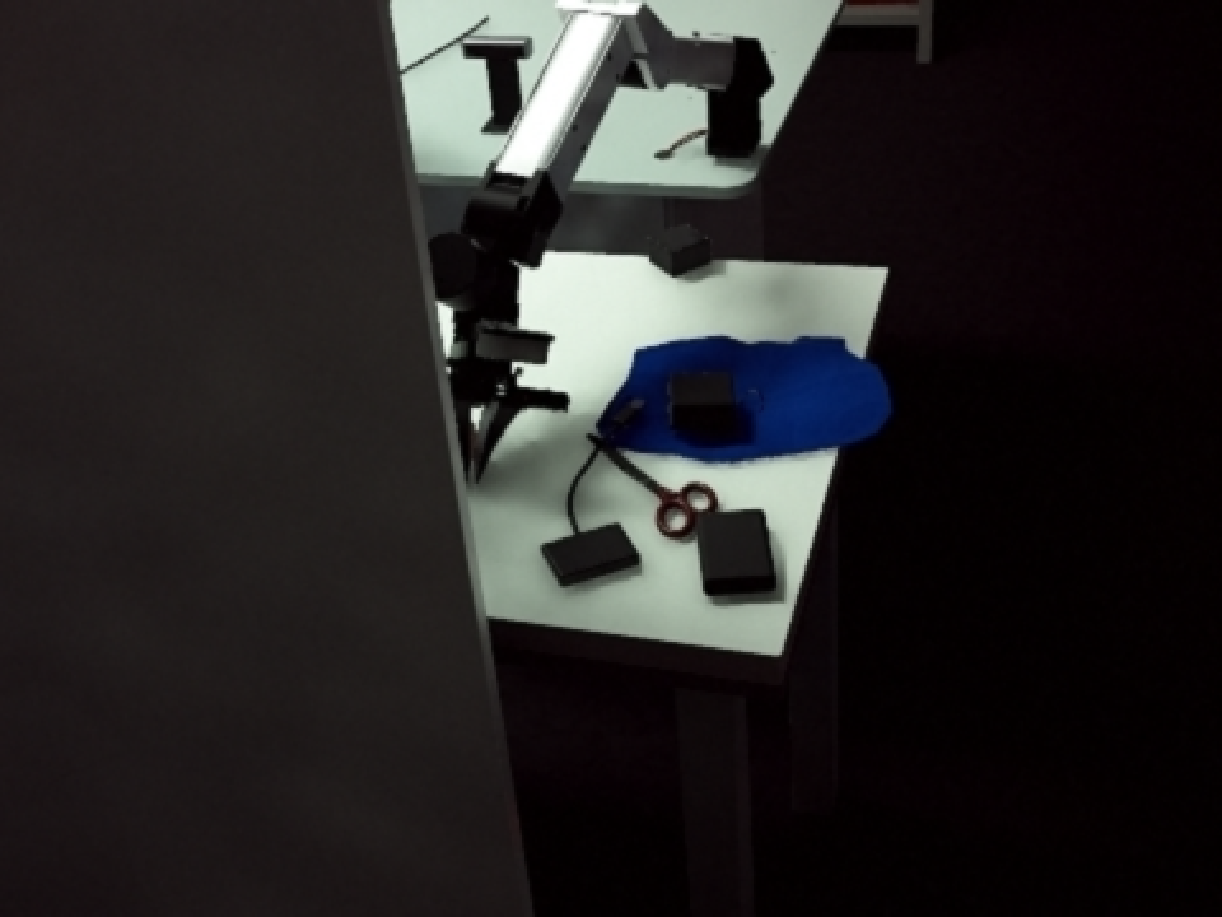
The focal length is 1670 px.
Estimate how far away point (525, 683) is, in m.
2.391
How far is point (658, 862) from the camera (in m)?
2.094
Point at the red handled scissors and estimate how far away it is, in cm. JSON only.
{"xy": [670, 503], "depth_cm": 144.8}
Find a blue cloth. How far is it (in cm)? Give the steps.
Pixel: (795, 388)
Opposite edges: (614, 399), (890, 399)
Size in the image = 890 - 614 = 276 px
Physical size: about 25.2 cm
Depth = focal length * physical size / size in the image = 1670 * 25.2 / 276 = 152.5 cm
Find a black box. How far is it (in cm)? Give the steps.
Pixel: (678, 243)
Opposite edges: (650, 262), (707, 239)
Size in the image = sqrt((707 - 650)^2 + (262 - 239)^2) = 61 px
Physical size: about 6.6 cm
Depth = focal length * physical size / size in the image = 1670 * 6.6 / 61 = 180.7 cm
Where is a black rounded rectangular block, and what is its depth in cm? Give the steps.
Pixel: (726, 538)
Opposite edges: (700, 555), (771, 549)
Size in the image = sqrt((771 - 700)^2 + (555 - 549)^2) = 71 px
Physical size: about 5.7 cm
Depth = focal length * physical size / size in the image = 1670 * 5.7 / 71 = 134.1 cm
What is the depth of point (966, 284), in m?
3.082
